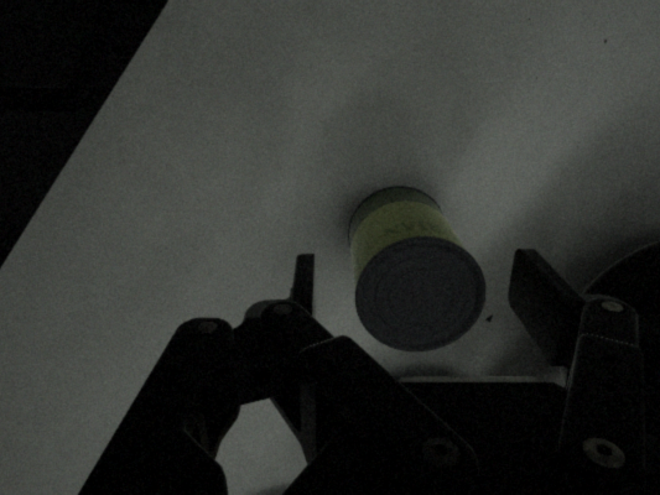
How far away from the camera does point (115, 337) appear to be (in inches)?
9.50

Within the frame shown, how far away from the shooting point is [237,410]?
0.404ft

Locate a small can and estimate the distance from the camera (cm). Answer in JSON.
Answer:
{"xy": [395, 227], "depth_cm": 16.8}

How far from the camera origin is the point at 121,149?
0.667 ft

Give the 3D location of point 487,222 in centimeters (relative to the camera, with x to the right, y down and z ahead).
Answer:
(7.1, -1.1, 21.8)

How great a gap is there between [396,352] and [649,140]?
0.476ft

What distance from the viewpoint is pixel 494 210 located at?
216 millimetres

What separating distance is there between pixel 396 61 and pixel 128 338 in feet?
0.605

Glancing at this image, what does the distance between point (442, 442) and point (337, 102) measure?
0.494 feet

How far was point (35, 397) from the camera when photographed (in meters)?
0.257

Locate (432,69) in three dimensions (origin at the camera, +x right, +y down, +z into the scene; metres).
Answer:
(0.041, -0.071, 0.192)

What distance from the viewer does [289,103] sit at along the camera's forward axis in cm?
19.6

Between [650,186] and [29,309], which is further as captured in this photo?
[29,309]

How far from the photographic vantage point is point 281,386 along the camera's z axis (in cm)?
12.3

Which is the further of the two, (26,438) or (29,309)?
(26,438)

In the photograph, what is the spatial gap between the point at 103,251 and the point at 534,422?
0.651ft

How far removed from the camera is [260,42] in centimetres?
18.7

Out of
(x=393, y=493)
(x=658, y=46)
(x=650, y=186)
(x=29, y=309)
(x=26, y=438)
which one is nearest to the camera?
(x=393, y=493)
